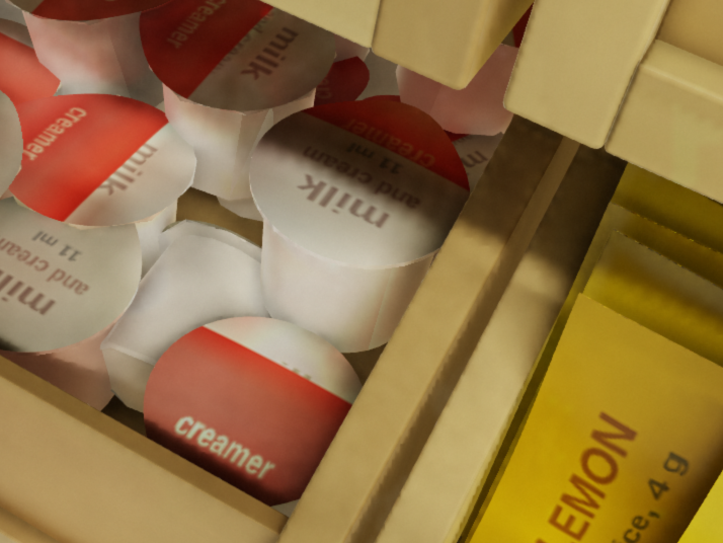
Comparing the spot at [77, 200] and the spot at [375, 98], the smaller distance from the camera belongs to the spot at [77, 200].
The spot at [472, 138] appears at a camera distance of 21.9cm.
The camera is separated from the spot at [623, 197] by 13.9cm.
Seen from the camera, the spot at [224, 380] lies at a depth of 17.2cm.
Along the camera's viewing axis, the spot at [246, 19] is 20.2cm out.
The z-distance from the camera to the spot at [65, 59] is 20.6cm.
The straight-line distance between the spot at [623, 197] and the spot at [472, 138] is 8.2cm.
